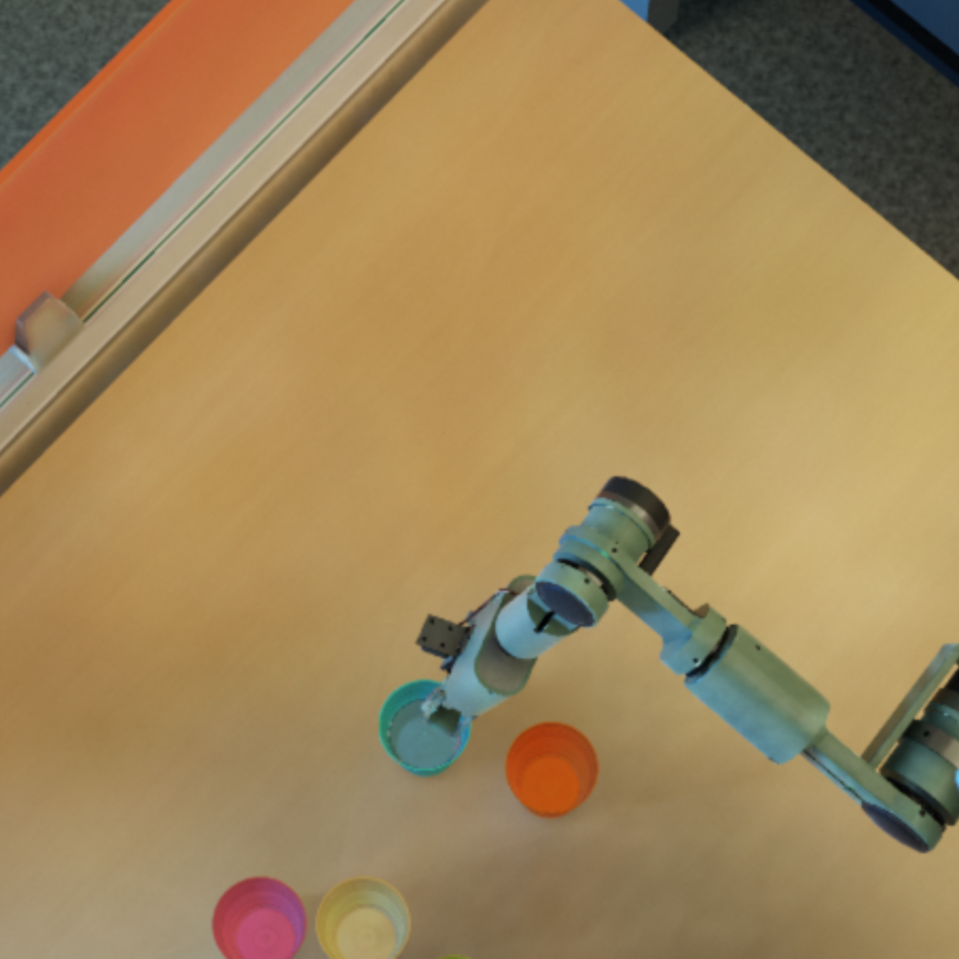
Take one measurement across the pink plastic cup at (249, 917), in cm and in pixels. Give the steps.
Actual span ≈ 7.8 cm
Endpoints: (211, 917), (306, 917)
Apparent span = 306 - 211 = 95 px
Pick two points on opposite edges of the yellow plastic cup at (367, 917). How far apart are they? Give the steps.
Actual span ≈ 7.7 cm
Endpoints: (315, 917), (410, 917)
Apparent span = 410 - 315 = 95 px
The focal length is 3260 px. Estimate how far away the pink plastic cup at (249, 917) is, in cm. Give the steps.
Distance = focal length × actual span / apparent span = 3260 × 7.8 / 95 = 267.7 cm
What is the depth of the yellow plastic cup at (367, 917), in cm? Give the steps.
Distance = focal length × actual span / apparent span = 3260 × 7.7 / 95 = 264.2 cm
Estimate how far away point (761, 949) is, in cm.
272.2
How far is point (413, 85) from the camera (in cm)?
295.2
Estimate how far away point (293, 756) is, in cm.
277.5
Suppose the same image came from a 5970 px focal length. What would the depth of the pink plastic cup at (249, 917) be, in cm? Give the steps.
Distance = focal length × actual span / apparent span = 5970 × 7.8 / 95 = 490.2 cm
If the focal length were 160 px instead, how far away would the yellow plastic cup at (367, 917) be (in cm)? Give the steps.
Distance = focal length × actual span / apparent span = 160 × 7.7 / 95 = 13.0 cm
